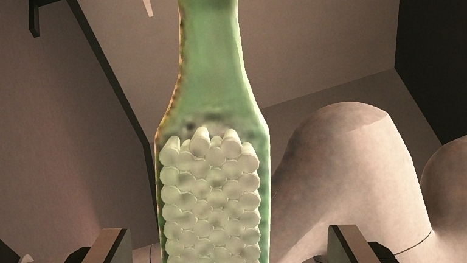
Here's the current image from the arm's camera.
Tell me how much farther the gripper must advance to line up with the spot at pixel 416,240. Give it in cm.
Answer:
~29.3 centimetres
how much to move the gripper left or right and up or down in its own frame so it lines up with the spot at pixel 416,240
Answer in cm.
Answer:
right by 15.6 centimetres and down by 11.4 centimetres
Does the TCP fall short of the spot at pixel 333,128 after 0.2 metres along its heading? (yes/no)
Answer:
yes
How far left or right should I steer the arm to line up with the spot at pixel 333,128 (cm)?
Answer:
right by 8.7 centimetres
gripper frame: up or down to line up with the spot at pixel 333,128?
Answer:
down
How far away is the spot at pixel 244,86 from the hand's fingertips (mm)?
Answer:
~48 millimetres
